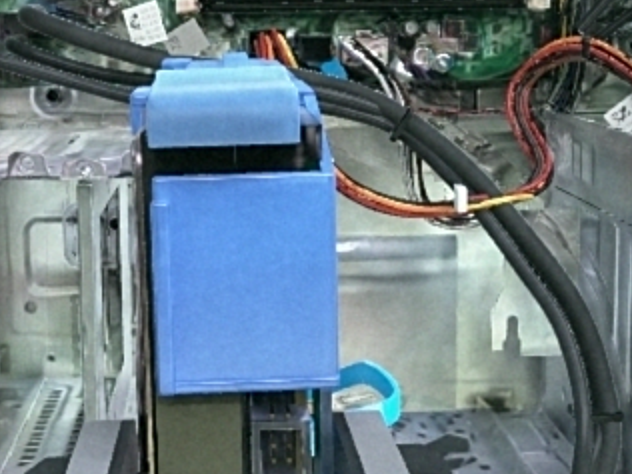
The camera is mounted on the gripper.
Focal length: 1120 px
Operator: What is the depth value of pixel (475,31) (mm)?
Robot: It's 486 millimeters away.
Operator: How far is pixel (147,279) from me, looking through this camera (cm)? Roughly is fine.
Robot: Roughly 14 centimeters from the viewpoint.
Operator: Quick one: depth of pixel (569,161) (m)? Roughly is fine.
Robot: The camera is 0.47 meters from pixel (569,161).
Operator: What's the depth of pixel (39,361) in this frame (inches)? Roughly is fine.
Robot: Its depth is about 20 inches.
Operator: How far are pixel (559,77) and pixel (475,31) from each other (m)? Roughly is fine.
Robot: Approximately 0.04 meters.
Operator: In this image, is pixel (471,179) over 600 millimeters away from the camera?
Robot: no
